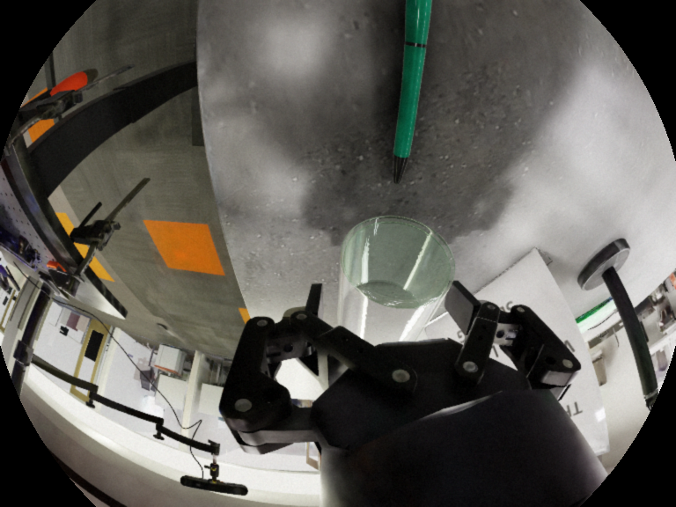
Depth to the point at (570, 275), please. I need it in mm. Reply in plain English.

The point at (570, 275) appears at a camera distance of 249 millimeters.

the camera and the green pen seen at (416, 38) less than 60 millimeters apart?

No.

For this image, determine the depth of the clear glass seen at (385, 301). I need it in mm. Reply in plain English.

From the lens, the clear glass seen at (385, 301) is about 128 millimeters away.

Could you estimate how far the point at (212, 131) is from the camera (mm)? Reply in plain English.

Measured from the camera, the point at (212, 131) is 123 millimeters away.

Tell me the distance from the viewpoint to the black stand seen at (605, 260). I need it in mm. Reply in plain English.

Seen from the camera, the black stand seen at (605, 260) lies at a depth of 194 millimeters.

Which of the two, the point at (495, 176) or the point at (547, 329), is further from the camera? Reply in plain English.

Out of the point at (495, 176) and the point at (547, 329), the one further from the camera is the point at (495, 176).

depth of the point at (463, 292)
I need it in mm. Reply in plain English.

The point at (463, 292) lies at roughly 134 millimeters from the camera.

